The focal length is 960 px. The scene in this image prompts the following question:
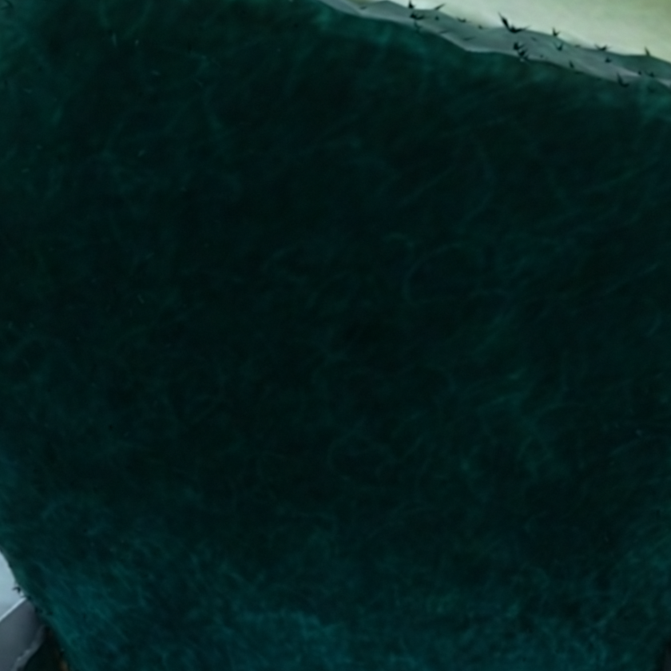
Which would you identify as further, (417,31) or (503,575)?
(503,575)

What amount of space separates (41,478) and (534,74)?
44 mm

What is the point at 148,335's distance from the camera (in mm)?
62

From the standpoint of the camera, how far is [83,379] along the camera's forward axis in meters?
0.064

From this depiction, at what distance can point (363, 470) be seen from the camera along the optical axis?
67 mm

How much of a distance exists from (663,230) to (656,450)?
0.056 ft

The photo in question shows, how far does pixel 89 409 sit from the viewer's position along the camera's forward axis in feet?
0.215

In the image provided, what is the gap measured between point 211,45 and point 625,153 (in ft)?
0.077

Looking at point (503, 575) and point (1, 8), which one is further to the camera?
point (503, 575)

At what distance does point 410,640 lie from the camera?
7.6 centimetres

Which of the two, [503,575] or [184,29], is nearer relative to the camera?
[184,29]

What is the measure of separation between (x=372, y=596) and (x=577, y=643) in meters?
0.017

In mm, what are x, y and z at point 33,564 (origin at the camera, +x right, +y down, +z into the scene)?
(-24, 18, 76)

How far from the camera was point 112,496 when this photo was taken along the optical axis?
2.74 inches

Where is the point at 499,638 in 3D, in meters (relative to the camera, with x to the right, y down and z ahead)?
(0.013, 0.024, 0.076)

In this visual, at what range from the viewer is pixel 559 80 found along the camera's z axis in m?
0.052

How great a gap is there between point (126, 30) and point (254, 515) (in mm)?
35

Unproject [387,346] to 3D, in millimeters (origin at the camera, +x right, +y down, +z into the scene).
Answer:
(3, 1, 61)

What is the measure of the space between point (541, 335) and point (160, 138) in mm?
26

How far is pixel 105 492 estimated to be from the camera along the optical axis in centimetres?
7.0

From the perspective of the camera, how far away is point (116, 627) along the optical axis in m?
0.078
